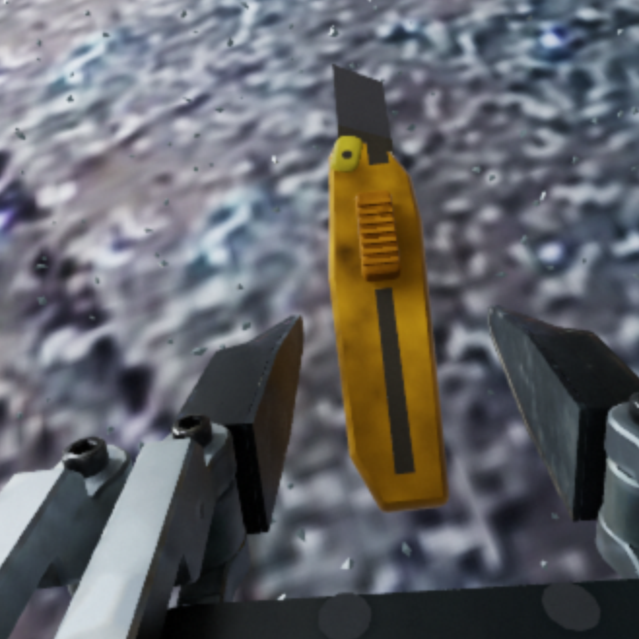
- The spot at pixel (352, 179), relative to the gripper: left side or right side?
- left
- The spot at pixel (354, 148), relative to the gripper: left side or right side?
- left
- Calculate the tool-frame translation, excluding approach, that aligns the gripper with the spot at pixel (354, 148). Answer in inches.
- left by 0.4 in; up by 1.6 in
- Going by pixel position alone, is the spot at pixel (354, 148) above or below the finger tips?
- above
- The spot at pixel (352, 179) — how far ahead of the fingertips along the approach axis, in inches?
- 1.0 in
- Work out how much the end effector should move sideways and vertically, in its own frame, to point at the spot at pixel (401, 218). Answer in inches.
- right by 0.1 in; up by 0.9 in
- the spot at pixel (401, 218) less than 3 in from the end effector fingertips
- yes
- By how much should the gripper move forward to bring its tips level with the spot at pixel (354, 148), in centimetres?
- 3.2 cm
